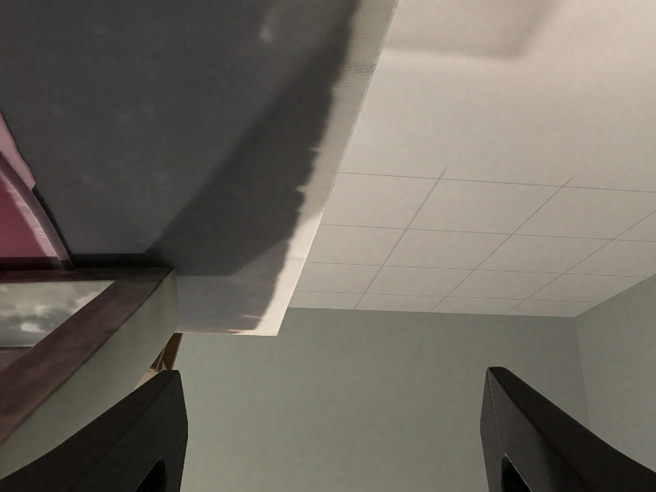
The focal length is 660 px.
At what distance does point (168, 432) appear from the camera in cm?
10.4

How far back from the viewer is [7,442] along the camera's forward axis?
21.2 centimetres

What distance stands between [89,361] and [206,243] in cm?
11.9

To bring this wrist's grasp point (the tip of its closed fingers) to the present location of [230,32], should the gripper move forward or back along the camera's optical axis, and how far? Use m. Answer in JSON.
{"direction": "forward", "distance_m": 0.096}

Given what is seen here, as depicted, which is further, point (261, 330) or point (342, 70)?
point (261, 330)

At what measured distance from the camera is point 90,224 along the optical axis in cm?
35.5

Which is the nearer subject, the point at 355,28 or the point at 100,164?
the point at 355,28

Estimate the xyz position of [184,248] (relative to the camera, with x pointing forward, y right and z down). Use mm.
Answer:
(390, -84, 2)

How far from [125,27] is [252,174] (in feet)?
0.343

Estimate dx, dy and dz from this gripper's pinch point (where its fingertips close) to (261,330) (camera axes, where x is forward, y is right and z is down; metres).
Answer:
(0.464, -0.059, 0.048)

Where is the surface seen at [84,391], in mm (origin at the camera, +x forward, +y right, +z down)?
(272, -100, 60)

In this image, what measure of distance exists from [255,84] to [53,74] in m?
0.070

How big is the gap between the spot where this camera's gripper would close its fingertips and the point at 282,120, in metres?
0.164

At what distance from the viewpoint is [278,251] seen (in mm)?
394

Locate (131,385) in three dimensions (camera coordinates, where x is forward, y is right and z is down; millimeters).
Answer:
(332, -99, 70)

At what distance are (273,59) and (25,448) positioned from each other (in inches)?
6.11

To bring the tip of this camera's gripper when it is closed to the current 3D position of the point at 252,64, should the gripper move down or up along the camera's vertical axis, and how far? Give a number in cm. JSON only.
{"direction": "up", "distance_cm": 8.8}

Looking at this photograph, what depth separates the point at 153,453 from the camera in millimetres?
96

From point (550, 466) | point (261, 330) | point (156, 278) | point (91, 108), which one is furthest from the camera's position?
point (261, 330)

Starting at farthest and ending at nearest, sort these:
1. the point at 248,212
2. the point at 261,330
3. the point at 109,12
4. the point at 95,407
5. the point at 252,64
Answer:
the point at 261,330
the point at 248,212
the point at 95,407
the point at 252,64
the point at 109,12

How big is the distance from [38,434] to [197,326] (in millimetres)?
331

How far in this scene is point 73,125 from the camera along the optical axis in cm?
26.2

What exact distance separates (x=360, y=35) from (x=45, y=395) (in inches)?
6.67

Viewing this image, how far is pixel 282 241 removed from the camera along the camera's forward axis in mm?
379

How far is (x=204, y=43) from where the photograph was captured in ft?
0.707

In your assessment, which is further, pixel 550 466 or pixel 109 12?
pixel 109 12

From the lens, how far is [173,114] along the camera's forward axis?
255mm
